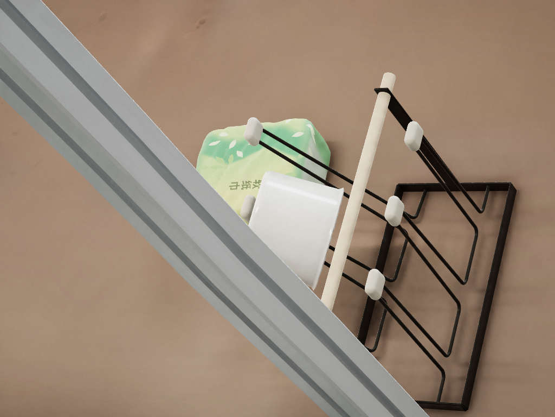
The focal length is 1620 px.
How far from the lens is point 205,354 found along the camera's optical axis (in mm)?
1610

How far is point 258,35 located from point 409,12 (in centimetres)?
18.4

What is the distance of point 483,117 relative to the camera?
5.229ft

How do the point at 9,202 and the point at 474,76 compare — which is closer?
the point at 474,76

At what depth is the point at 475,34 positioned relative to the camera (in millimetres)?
1652

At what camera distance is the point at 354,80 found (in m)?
1.698

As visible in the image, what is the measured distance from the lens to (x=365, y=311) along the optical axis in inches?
60.10

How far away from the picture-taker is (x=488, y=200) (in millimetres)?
1541

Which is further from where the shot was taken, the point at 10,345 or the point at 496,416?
the point at 10,345

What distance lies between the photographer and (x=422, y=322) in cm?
150.7

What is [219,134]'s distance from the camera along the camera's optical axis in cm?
167.3

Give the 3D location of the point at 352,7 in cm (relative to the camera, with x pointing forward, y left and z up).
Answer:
(175.2, -8.1, 21.7)

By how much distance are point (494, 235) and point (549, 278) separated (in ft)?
0.256

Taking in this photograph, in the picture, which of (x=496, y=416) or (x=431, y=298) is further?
(x=431, y=298)

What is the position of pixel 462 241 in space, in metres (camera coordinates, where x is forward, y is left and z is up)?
(1.532, -0.175, -0.031)

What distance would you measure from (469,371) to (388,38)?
42.0 cm

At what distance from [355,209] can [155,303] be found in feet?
1.198
